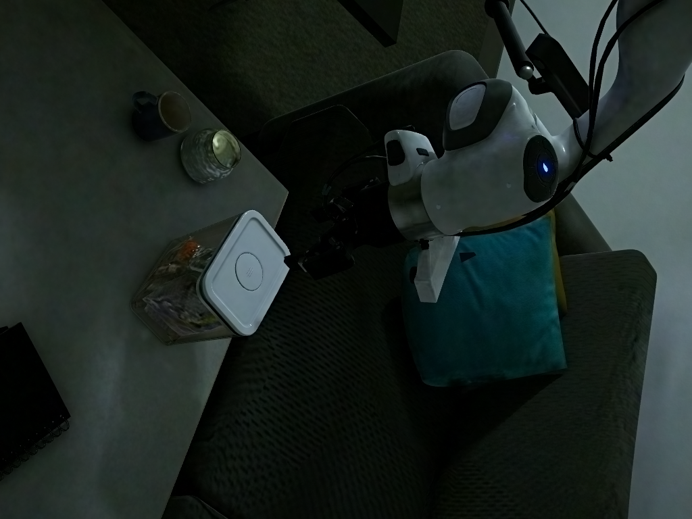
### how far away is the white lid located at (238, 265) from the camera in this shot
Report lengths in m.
1.22 m.

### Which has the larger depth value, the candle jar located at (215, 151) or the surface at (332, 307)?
The surface at (332, 307).

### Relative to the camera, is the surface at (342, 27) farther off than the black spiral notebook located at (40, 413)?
Yes.

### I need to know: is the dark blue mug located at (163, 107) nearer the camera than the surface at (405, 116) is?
Yes.

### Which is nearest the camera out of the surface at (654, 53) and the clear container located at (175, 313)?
The surface at (654, 53).

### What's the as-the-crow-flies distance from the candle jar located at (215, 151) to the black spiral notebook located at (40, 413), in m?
0.47 m.

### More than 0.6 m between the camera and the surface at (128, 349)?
Yes.

